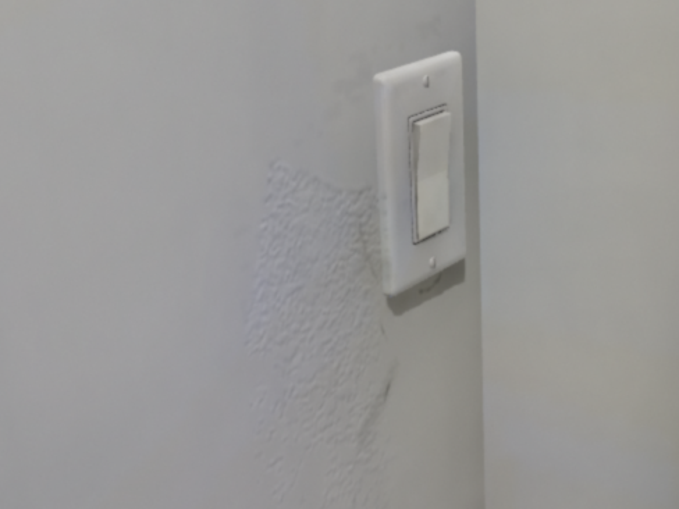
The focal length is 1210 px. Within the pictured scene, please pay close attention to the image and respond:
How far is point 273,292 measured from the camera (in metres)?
0.540

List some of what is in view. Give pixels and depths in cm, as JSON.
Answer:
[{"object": "light switch", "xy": [437, 205], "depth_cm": 61.9}]

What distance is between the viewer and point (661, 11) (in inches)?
22.36

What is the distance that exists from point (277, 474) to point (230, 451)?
0.130 ft

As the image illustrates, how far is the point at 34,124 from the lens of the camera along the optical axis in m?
0.420

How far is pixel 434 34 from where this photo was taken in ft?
1.982

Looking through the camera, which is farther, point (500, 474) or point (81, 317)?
point (500, 474)

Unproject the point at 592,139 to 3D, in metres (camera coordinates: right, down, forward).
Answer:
(0.128, -0.058, 0.613)

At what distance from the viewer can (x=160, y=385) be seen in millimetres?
493

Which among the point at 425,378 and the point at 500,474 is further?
the point at 500,474

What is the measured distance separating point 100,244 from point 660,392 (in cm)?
32.5

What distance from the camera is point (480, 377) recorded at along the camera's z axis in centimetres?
70.5

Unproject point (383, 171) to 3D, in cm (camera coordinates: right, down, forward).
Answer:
(2.1, -4.0, 58.4)

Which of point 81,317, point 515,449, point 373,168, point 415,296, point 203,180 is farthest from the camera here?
point 515,449

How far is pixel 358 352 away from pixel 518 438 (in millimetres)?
153

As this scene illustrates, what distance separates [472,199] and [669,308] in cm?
12.1

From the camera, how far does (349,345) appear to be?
594mm

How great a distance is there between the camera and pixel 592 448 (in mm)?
675
